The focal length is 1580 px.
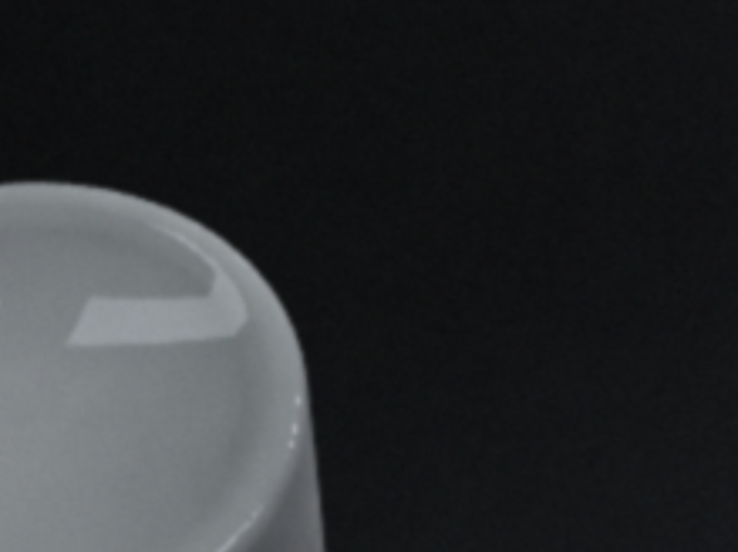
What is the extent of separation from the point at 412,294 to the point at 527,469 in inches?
2.06

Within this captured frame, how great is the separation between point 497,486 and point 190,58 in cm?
14.6

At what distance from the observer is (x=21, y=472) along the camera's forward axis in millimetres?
182

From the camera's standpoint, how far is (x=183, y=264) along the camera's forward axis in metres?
0.201

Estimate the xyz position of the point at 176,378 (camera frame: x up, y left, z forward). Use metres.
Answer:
(-0.012, 0.023, 0.191)

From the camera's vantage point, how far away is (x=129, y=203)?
20.5 cm

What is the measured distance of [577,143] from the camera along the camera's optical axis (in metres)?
0.397

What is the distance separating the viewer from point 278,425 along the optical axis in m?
0.185

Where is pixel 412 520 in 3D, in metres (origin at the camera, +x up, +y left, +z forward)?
(-0.050, -0.009, 0.326)

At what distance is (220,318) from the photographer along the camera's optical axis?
0.646 feet

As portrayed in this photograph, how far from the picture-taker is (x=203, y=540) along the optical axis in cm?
17.5

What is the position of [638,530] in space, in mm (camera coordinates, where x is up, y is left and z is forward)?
(-53, -56, 326)

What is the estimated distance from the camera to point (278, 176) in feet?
1.262

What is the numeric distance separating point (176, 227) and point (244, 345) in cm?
2.0

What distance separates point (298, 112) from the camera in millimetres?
399

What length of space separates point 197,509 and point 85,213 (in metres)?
0.045
